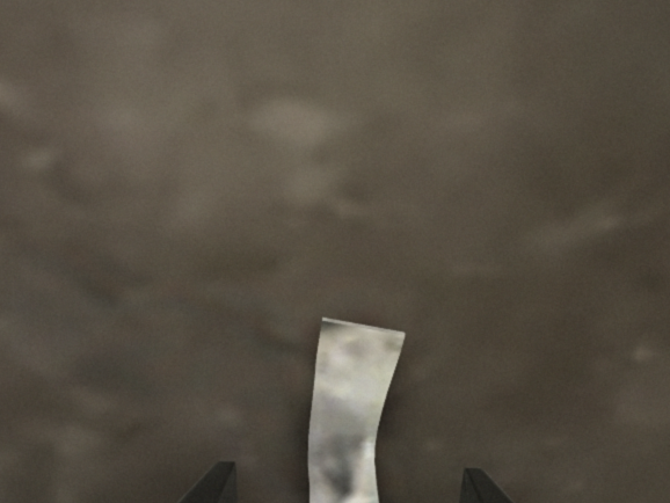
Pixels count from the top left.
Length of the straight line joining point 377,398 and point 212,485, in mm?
I get 29 millimetres.

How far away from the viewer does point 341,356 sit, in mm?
Close to 108 millimetres.

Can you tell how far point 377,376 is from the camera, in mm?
The camera is 109 millimetres from point 377,376.

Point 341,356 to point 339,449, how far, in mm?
My estimate is 17 millimetres.

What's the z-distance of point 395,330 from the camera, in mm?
Its depth is about 109 millimetres.

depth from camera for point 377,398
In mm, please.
About 110 millimetres.

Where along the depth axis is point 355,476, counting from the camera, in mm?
Roughly 115 millimetres.

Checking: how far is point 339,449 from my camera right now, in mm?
Somewhere near 114 millimetres.

